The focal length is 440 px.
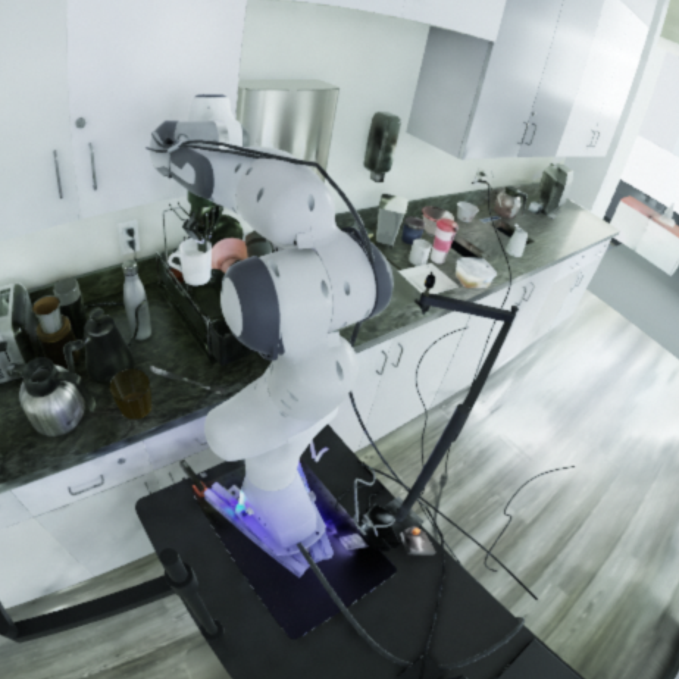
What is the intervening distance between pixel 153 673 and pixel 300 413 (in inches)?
55.12

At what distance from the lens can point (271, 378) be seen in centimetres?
57.4

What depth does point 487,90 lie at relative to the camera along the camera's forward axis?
1381 millimetres

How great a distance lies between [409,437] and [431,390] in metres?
0.27

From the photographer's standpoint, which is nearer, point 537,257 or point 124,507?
point 124,507

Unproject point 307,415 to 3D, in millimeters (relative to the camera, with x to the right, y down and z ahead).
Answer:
(-42, 99, 567)

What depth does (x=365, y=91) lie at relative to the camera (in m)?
1.47

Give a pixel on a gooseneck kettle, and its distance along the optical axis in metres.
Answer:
(103, 356), 1.054 metres

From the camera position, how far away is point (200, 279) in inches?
37.25

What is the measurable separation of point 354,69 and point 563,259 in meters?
1.50

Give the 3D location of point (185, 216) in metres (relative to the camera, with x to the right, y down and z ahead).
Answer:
(-0.529, -0.411, 1.392)

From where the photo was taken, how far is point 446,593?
91.9 centimetres

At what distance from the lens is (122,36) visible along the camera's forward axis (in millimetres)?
655

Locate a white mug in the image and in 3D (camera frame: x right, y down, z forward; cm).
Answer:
(193,266), at (-32.1, -15.5, 91.2)

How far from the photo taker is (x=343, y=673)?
29.71 inches

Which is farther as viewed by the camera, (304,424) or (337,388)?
(304,424)

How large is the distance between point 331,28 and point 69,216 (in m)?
1.04

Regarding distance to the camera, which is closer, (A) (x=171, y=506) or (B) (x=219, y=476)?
(A) (x=171, y=506)

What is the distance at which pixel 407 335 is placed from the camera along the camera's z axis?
1.56m
